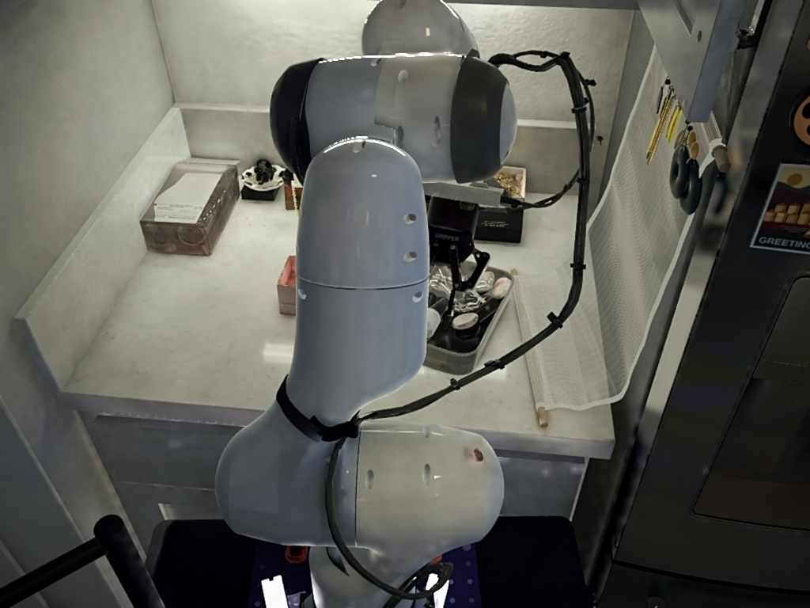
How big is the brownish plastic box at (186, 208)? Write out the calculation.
Real span ≈ 15.8 cm
Endpoints: (149, 206), (232, 211)
Span in pixels = √((232 - 149)² + (211 - 206)²) = 83 px
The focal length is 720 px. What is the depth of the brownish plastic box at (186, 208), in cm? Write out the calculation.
Depth = focal length × real span / span in pixels = 720 × 15.8 / 83 = 137.1 cm
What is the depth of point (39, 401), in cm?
107.2
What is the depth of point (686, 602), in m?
1.100
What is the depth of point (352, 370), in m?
0.563
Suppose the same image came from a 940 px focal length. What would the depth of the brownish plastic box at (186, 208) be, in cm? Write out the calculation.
Depth = focal length × real span / span in pixels = 940 × 15.8 / 83 = 178.9 cm
